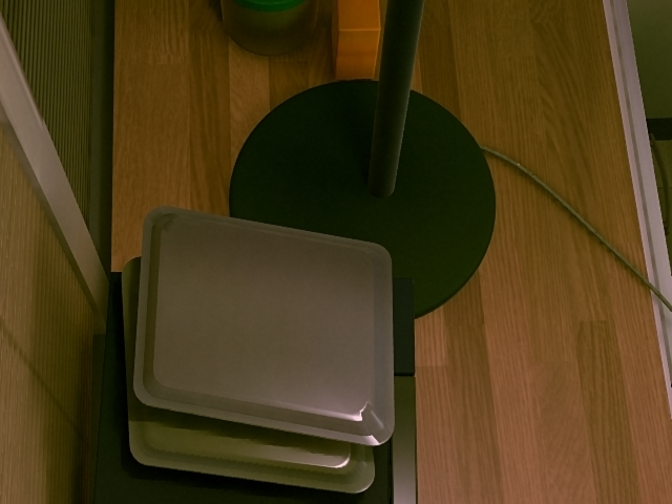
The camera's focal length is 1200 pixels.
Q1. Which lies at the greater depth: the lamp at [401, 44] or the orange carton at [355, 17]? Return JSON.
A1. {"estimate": "orange carton"}

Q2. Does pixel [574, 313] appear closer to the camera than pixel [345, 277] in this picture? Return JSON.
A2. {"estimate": false}

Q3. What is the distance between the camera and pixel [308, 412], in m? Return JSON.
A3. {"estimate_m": 0.97}

